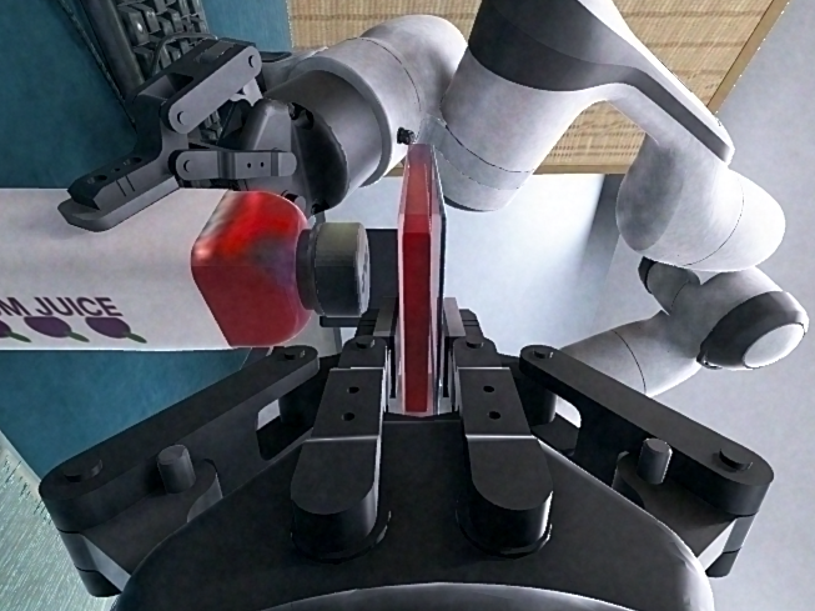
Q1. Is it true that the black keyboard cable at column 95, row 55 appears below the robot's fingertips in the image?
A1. no

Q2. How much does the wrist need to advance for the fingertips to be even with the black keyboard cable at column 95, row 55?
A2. 18.8 centimeters

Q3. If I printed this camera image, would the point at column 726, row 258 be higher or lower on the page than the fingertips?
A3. higher

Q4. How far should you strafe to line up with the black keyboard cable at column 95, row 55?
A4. left by 21.0 centimeters

